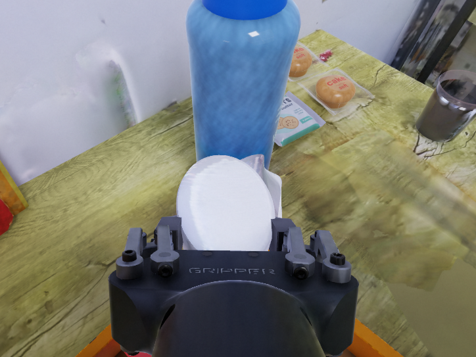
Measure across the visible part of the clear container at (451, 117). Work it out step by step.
Actual span ≈ 7.5 cm
Opposite edges: (436, 86), (470, 123)
Span in pixels = √((470 - 436)² + (123 - 86)²) = 50 px
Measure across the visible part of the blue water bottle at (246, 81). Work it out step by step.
Actual span ≈ 9.8 cm
Opposite edges: (190, 79), (287, 83)
Span in pixels = √((287 - 190)² + (83 - 79)²) = 97 px
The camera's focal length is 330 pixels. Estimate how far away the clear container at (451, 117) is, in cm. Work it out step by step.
Depth = focal length · actual span / span in pixels = 330 · 7.5 / 50 = 49.5 cm
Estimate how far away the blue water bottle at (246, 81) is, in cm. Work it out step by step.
Depth = focal length · actual span / span in pixels = 330 · 9.8 / 97 = 33.3 cm
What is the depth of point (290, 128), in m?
0.512
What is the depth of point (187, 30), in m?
0.297
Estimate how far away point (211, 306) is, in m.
0.084
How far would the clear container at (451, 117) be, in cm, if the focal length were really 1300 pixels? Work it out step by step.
Depth = focal length · actual span / span in pixels = 1300 · 7.5 / 50 = 195.0 cm
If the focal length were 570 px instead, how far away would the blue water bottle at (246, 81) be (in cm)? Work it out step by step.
Depth = focal length · actual span / span in pixels = 570 · 9.8 / 97 = 57.6 cm
